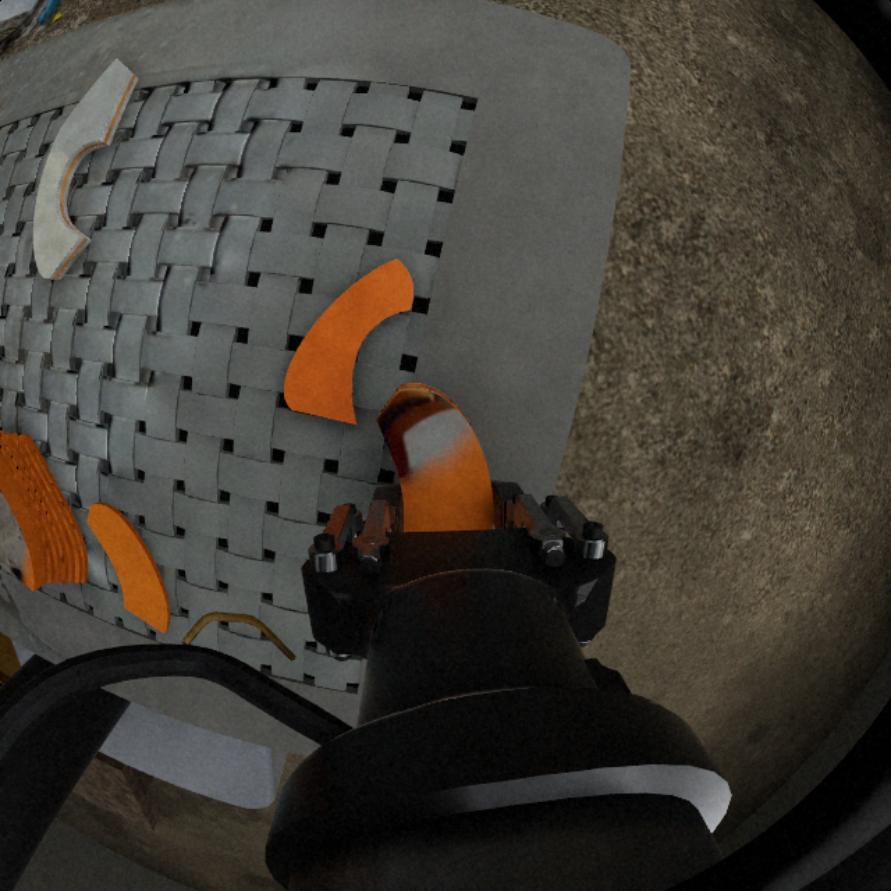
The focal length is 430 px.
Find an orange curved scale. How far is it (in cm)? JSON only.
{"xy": [435, 443], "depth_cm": 18.4}
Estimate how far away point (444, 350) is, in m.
0.236
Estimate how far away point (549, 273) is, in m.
0.230
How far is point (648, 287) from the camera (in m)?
0.600
